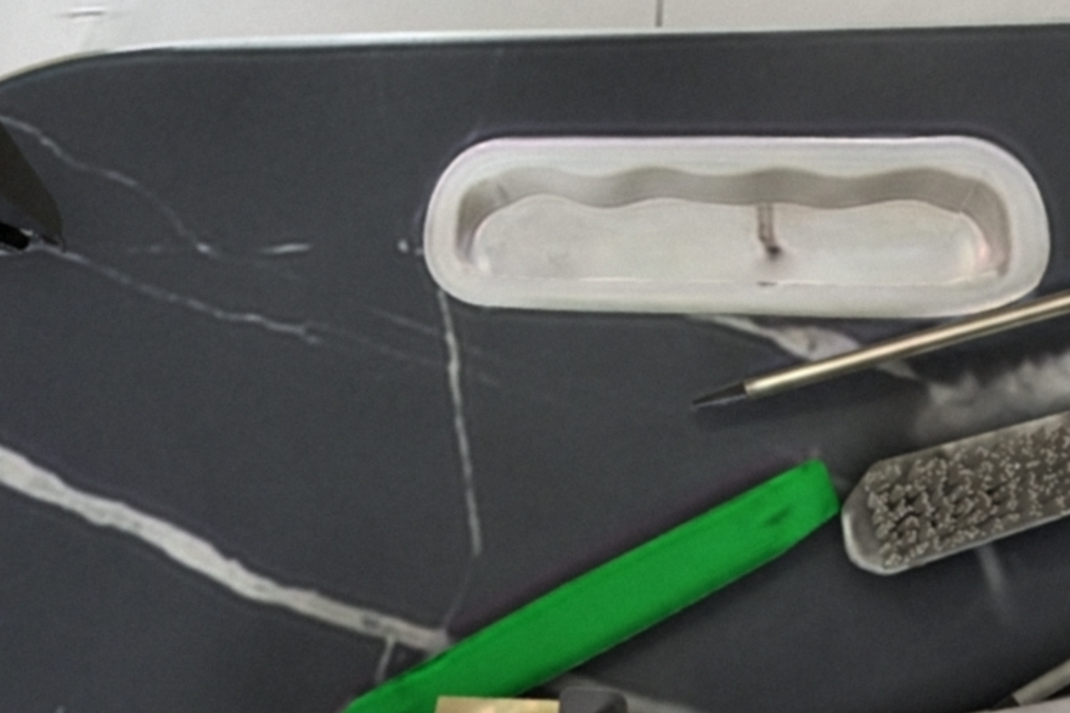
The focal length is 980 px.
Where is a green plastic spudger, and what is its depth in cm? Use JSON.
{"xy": [676, 560], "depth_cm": 15.8}
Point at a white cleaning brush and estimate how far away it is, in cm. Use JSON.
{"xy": [947, 482], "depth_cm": 15.2}
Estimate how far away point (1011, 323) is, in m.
0.158
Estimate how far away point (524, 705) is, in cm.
10.0
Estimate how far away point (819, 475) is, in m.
0.161
